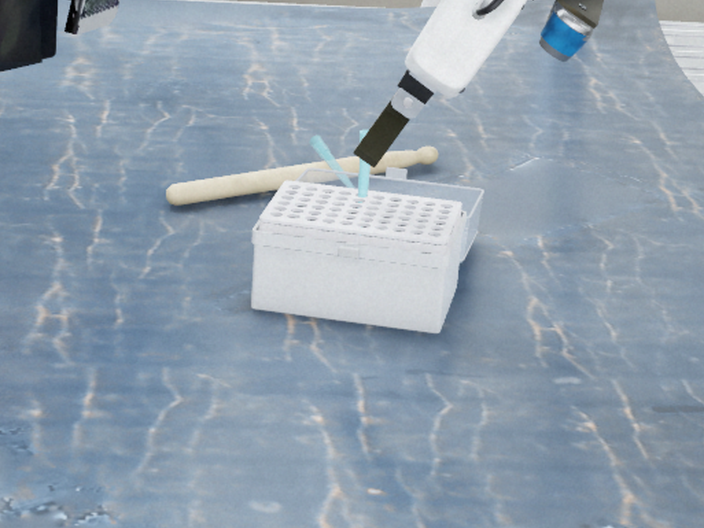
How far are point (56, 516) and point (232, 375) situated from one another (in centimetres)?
18.8

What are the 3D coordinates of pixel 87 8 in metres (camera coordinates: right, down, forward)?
(-0.137, -0.132, 1.030)

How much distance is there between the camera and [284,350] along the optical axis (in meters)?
1.141

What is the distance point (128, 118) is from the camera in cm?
153.5

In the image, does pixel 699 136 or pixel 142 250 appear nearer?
pixel 142 250

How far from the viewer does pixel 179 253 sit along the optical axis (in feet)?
4.178

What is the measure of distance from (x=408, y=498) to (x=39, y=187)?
1.604 feet

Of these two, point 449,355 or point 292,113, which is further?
point 292,113

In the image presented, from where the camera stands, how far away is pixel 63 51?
1703 millimetres

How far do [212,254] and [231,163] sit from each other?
7.34 inches

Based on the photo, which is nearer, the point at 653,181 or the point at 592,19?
the point at 592,19

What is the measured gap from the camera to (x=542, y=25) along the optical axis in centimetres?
188.4

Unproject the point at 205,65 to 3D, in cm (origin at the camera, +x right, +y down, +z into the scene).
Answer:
(-12.4, -16.9, 169.4)

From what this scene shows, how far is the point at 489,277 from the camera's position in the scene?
50.05 inches

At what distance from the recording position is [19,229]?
4.241 feet

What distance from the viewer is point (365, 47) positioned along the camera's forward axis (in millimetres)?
1786

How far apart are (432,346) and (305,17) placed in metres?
0.771

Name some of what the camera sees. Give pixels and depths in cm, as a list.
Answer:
- white pipette tip box [394,233]: 116.5 cm
- wooden stick [198,189]: 135.5 cm
